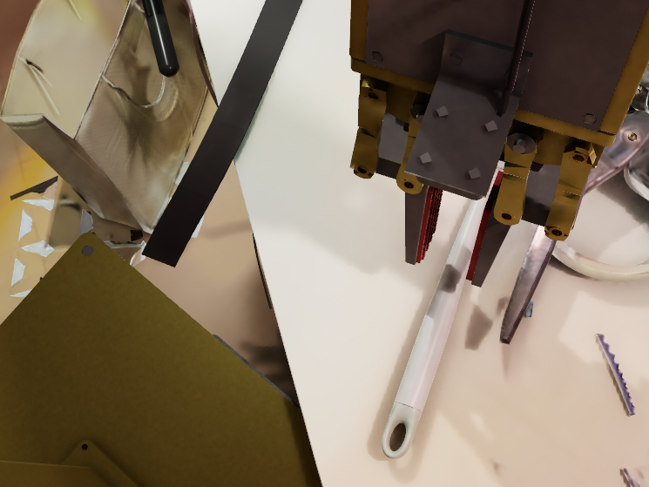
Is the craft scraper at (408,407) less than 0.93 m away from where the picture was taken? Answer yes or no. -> Yes
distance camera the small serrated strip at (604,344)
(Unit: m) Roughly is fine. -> 0.41 m
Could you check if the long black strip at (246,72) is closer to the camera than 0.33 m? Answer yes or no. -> No
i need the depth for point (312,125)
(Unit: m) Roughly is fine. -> 0.46 m
